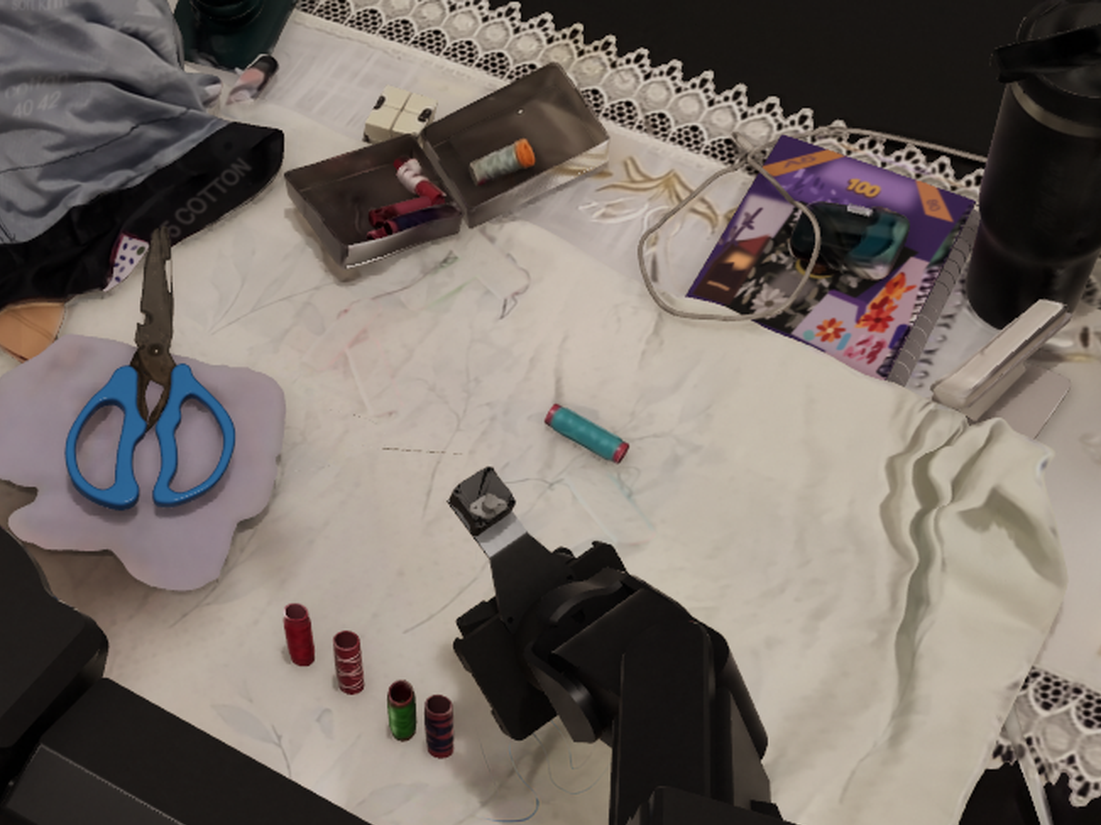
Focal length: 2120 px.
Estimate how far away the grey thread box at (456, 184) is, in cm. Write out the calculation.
Real size ≈ 8.2 cm
Opposite edges: (431, 123), (474, 228)
Size in the image = √((474 - 431)² + (228 - 123)²) = 113 px
Distance = focal length · real size / size in the image = 2120 · 8.2 / 113 = 153.8 cm
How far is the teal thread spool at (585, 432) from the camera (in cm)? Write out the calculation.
Real size ≈ 5.7 cm
Opposite edges: (548, 412), (625, 455)
Size in the image = √((625 - 548)² + (455 - 412)²) = 88 px
Distance = focal length · real size / size in the image = 2120 · 5.7 / 88 = 137.3 cm
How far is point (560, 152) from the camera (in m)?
1.492
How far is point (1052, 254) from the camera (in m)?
1.323
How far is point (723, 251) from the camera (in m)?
1.444
